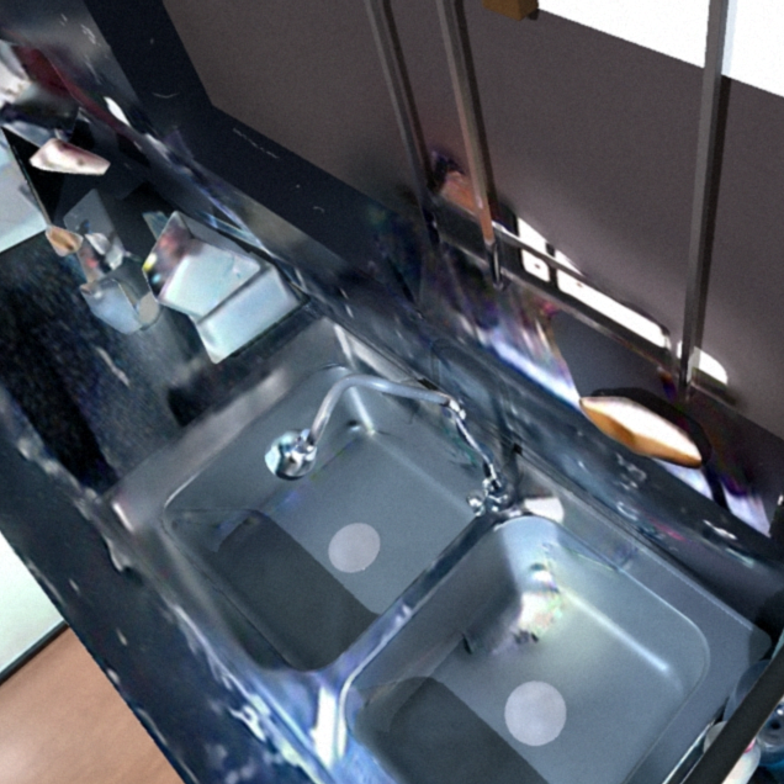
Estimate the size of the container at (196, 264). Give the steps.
Physical size ~ 14.4 cm
Edge pixels: (152, 248), (232, 292)
Size in pixels = sqrt((232 - 152)**2 + (292 - 248)**2) = 91 px
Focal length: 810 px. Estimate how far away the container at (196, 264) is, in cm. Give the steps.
Depth = focal length * physical size / size in pixels = 810 * 14.4 / 91 = 128.2 cm
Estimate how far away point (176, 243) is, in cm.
124.5
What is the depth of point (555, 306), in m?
1.03
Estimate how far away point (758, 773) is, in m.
0.87
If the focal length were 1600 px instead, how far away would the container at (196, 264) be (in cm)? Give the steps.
Depth = focal length * physical size / size in pixels = 1600 * 14.4 / 91 = 253.2 cm
